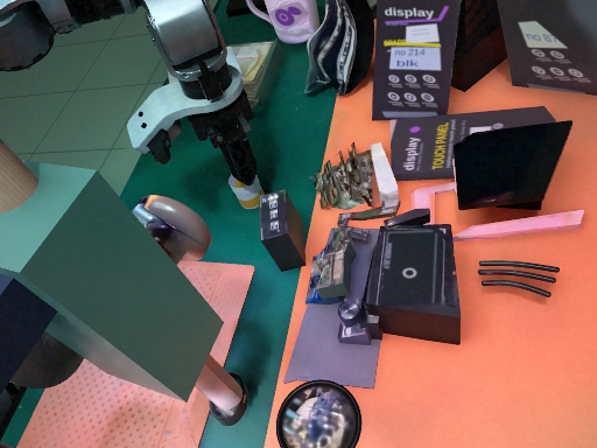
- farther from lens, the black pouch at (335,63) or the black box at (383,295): black pouch
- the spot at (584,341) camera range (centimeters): 42.0
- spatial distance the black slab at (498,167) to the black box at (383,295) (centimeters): 16.5
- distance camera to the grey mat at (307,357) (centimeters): 47.3
